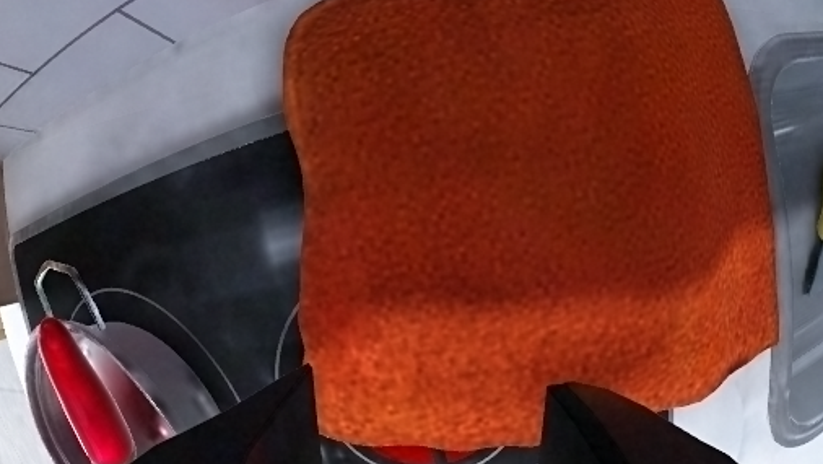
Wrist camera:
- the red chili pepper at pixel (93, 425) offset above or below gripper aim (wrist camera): 3.1 cm down
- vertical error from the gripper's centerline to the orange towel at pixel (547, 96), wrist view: 6.9 cm up
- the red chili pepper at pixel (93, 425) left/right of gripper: Left
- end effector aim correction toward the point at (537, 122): 2.5 cm right and 6.3 cm up
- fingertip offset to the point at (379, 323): 1.4 cm left, 1.3 cm up and 3.5 cm forward
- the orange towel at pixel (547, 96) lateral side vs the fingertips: Right
